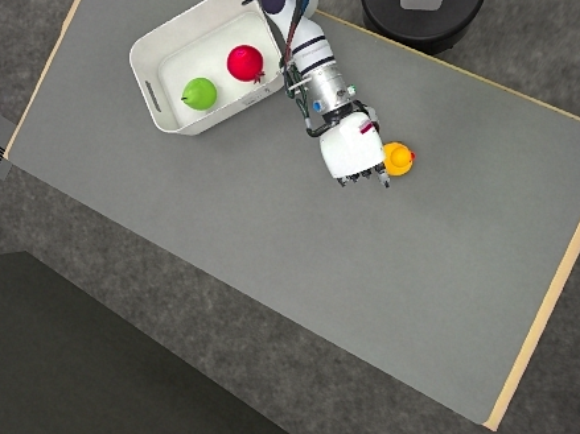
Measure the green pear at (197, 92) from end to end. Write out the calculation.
Actual span ≈ 6.5 cm
Edges: (188, 83), (211, 106)
Apparent span = √((211 - 188)² + (106 - 83)²) = 33 px
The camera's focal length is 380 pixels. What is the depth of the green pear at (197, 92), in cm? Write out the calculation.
Distance from the camera = focal length × actual span / apparent span = 380 × 6.5 / 33 = 74.8 cm
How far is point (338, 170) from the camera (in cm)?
59.2
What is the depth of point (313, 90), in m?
0.57
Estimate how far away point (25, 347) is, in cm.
126.2
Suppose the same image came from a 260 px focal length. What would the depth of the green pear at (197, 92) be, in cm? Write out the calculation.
Distance from the camera = focal length × actual span / apparent span = 260 × 6.5 / 33 = 51.2 cm
